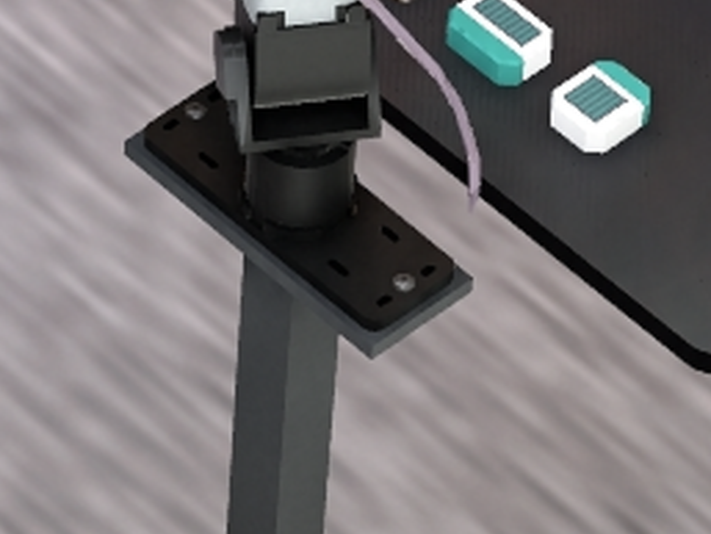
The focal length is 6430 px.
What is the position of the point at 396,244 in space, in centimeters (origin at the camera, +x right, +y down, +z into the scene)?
(2.4, -1.3, 369.2)

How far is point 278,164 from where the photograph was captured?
3.651m

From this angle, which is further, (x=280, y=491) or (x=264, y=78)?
(x=280, y=491)

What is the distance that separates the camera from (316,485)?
12.778 ft

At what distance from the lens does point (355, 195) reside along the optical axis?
3704mm

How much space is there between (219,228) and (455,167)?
6.08 inches

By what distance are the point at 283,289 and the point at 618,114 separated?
0.223m

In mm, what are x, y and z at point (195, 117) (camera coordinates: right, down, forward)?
(-93, -87, 3747)

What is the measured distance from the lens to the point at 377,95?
11.966ft

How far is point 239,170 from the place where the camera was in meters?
3.724

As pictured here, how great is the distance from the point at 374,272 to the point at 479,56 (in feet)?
0.630

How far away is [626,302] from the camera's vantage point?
3711 mm

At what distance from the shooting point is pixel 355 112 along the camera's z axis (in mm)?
3660

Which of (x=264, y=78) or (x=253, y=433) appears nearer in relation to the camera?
(x=264, y=78)

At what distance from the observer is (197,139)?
12.264 feet

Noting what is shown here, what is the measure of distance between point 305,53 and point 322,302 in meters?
0.153
